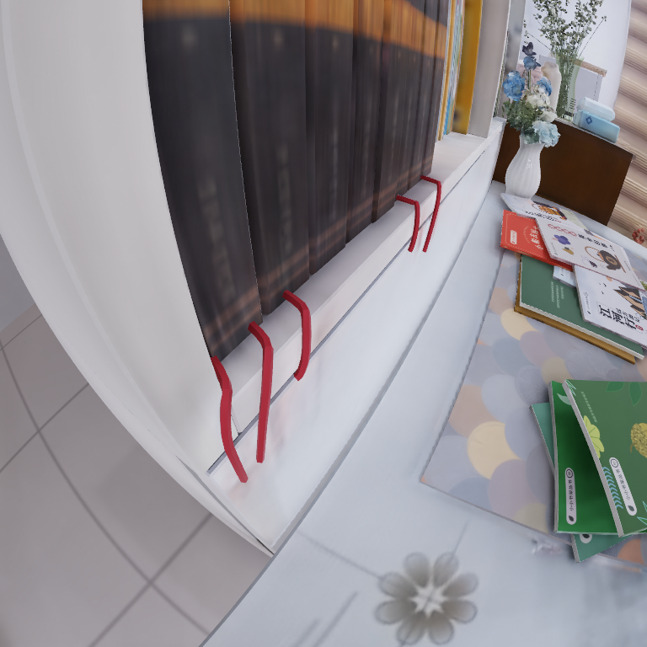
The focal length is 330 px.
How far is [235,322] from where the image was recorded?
9.0 centimetres

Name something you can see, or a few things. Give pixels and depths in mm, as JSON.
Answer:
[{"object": "blue bouquet", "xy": [515, 82], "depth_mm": 451}, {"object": "dark green book", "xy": [543, 298], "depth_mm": 397}, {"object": "white book", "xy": [606, 310], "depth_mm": 373}, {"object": "shelved book", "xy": [391, 160], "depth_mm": 141}]

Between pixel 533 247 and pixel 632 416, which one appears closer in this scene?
pixel 632 416

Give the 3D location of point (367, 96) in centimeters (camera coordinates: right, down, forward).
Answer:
(1.6, -8.4, 10.2)

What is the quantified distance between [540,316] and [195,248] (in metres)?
0.448

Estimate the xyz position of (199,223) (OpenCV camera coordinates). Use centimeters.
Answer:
(-2.7, -2.1, 6.5)

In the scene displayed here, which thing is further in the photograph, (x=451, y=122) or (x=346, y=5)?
(x=451, y=122)

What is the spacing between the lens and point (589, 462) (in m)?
0.223

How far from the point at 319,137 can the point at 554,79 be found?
1.168m

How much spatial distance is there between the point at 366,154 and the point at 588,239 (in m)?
0.664

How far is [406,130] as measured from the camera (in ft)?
0.483

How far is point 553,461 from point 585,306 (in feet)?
0.893

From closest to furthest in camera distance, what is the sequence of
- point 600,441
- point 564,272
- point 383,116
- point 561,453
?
point 383,116
point 600,441
point 561,453
point 564,272

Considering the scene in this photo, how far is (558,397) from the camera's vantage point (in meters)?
0.279

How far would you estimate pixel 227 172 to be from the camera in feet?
0.215

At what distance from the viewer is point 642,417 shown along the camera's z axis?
0.683 feet

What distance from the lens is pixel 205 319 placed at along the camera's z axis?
0.079 metres

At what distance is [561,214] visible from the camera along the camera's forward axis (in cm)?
62.7
